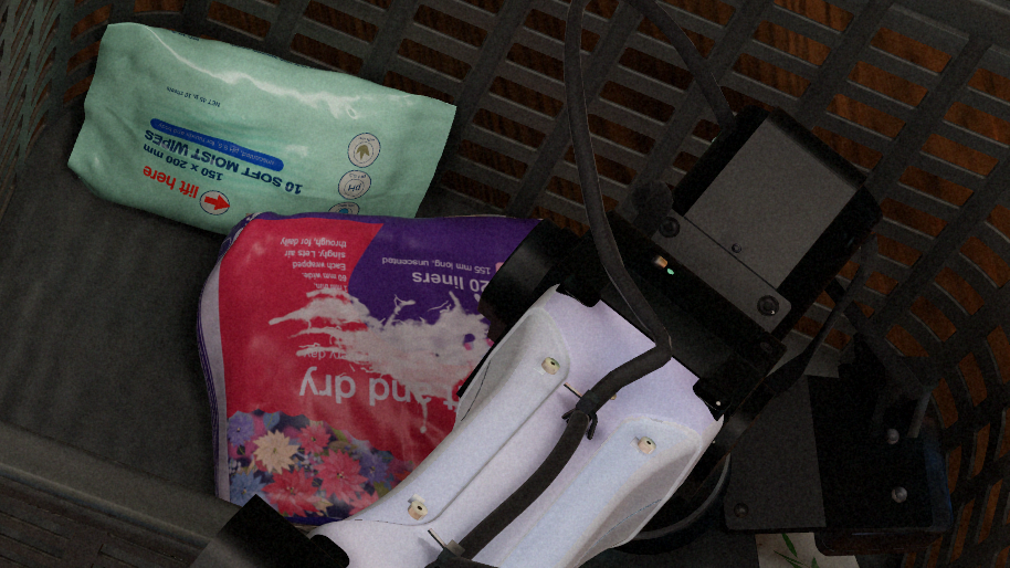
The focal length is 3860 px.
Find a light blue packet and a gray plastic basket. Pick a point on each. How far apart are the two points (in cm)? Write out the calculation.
Light blue packet: pixel (349, 144), depth: about 140.5 cm
Gray plastic basket: pixel (84, 344), depth: about 141.2 cm
Offset across the image: about 12.2 cm
Depth offset = 141.2 - 140.5 = 0.7 cm
Distance = sqrt(offset across the image^2 + depth offset^2) = sqrt(12.2^2 + 0.7^2) = 12.2 cm
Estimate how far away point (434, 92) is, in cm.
152.4
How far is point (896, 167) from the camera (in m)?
1.357
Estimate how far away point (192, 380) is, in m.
1.416
